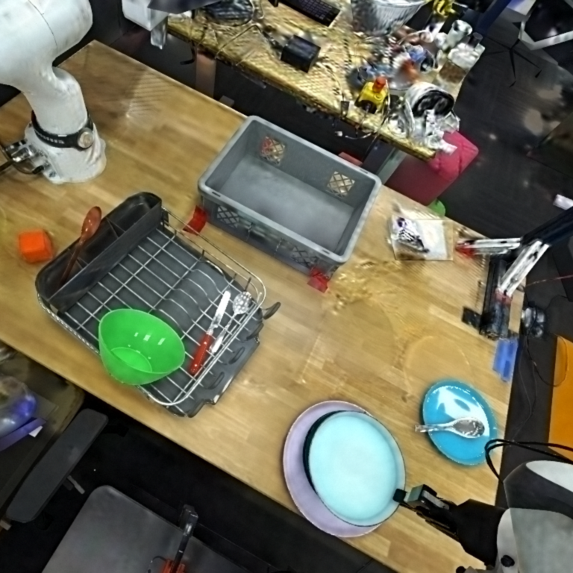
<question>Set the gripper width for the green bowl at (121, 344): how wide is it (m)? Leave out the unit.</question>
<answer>0.155</answer>
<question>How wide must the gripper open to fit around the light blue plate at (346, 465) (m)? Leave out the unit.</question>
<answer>0.180</answer>
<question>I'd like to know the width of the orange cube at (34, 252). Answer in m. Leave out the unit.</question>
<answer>0.067</answer>
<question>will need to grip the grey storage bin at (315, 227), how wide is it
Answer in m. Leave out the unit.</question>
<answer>0.392</answer>
